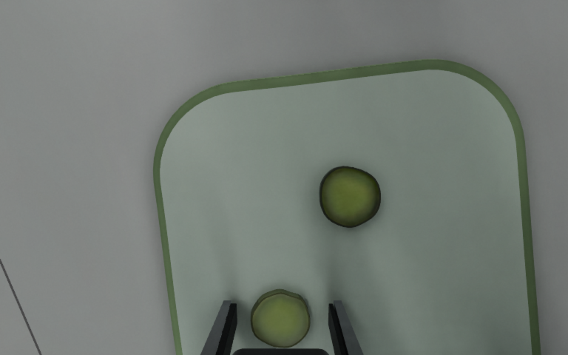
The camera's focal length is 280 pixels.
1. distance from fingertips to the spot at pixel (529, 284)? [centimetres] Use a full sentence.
Measured at the fingertips, my distance to the spot at pixel (529, 284) is 14 centimetres.
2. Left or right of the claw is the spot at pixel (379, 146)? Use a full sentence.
To center on the spot at pixel (379, 146), the arm must translate right.
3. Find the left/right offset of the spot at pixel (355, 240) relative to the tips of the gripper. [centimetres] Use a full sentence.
Measured sideways from the fingers, the position of the spot at pixel (355, 240) is 4 centimetres right.
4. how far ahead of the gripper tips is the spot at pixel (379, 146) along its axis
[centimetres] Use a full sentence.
To be level with the spot at pixel (379, 146), the gripper must still advance 2 centimetres.
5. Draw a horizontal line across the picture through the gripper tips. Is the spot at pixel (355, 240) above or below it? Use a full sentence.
The spot at pixel (355, 240) appears above the gripper tips in the picture.
